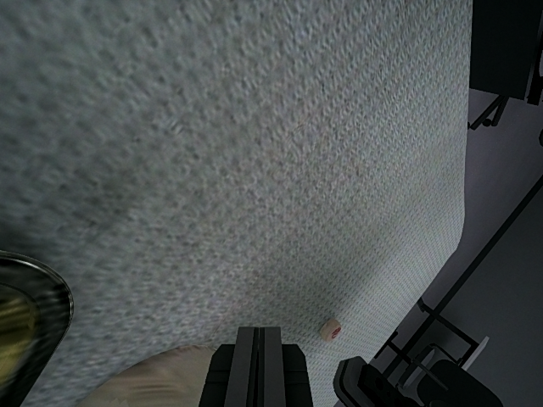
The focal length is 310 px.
how far should the hand go to the side and up or down to be in front of the spot at pixel (150, 406)
A rough figure will do.
Answer:
It needs 6 cm to the left and 8 cm down.
Side of the spot at pixel (486, 52) with respect to the end effector: left or right?
Answer:
The spot at pixel (486, 52)? right.
does the gripper need to shift left to line up with the spot at pixel (501, 4)
Answer:
no
How far should the end effector advance along its axis to be level with the spot at pixel (150, 406)? A rough figure will do.
Answer:
The spot at pixel (150, 406): 5 cm.
